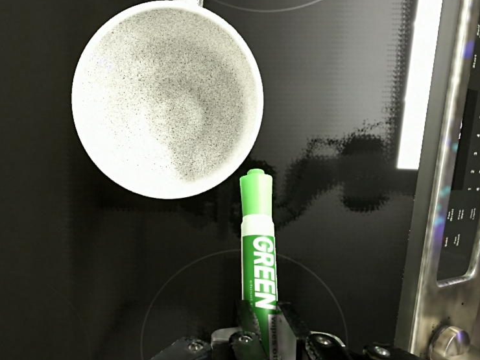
How far must the arm move sideways so the gripper is aligned with the stove knob near column 455, row 339?
Options: 22.1 centimetres to the left | 22.1 centimetres to the right
Answer:
22.1 centimetres to the right
Estimate the distance between the camera and the stove knob near column 455, row 339.
Options: 31.8 centimetres | 16.1 centimetres
Answer:
31.8 centimetres
To line the tool tip up with the stove knob near column 455, row 339, do you move up or down in the image?
Options: up | down
Answer:
down
